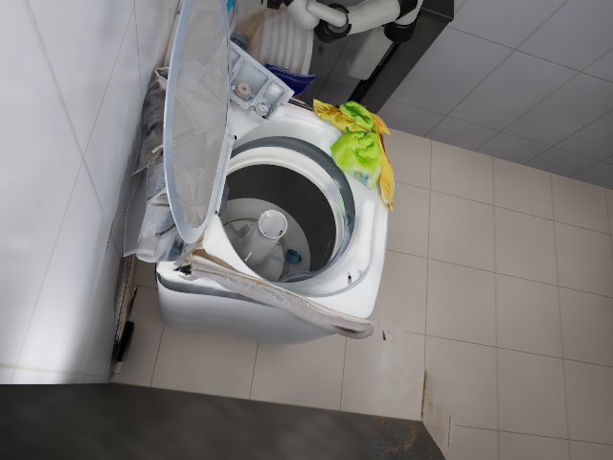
depth at the yellow cloth at (331, 112):
1.50 meters.
3D distance between point (301, 83) and the neon green cloth at (366, 149):
0.29 meters.
dist the washing machine lid at (192, 160) to the yellow cloth at (331, 112):
0.66 meters.
how much farther point (458, 124) is than the neon green cloth at (366, 149):
1.22 meters.
farther from camera (point (404, 96) vs the washing machine lid at (192, 160)):
Point (404, 96).
measured depth of point (343, 181):
1.62 meters.
camera range to point (301, 83):
1.45 meters.
nearer of point (271, 5) and point (463, 89):
Point (271, 5).
